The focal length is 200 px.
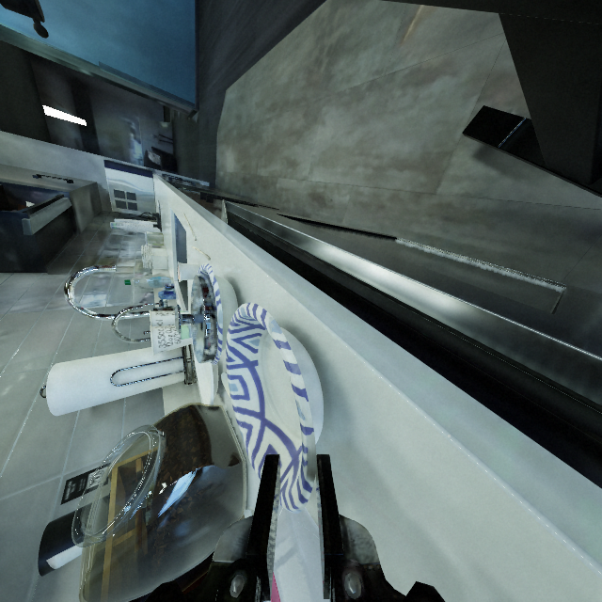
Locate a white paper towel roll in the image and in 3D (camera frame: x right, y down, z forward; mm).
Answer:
(92, 383), at (-544, 215, 522)

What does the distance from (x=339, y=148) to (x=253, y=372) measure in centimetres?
141.4

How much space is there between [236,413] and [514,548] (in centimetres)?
20.1

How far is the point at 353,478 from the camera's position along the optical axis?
0.430 ft

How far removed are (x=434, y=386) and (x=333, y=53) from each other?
6.016 feet

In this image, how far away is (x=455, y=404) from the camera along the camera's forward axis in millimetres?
101

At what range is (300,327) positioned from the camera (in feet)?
0.544

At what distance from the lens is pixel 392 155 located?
940mm

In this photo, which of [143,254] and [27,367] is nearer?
[27,367]

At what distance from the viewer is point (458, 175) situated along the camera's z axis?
0.749m

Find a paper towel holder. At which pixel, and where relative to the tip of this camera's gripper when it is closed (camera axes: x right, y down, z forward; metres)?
(186, 373), offset (-0.359, 0.142, 0.527)

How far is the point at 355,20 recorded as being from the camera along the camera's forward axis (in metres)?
1.038

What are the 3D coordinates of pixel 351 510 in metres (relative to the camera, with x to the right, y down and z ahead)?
(0.034, 0.141, 0.135)

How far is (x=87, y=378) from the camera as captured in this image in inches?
20.44

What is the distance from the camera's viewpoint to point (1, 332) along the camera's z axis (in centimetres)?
76.8

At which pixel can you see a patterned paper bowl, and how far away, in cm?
(287, 419), 19.4 cm

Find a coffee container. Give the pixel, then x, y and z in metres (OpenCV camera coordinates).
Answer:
(151, 508), at (-0.181, 0.251, 0.242)

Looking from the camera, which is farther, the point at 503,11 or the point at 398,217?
the point at 398,217

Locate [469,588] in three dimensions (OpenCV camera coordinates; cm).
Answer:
(7.0, 11.8, 8.2)

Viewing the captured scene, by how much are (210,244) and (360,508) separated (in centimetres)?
42.2

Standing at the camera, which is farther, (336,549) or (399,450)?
(399,450)
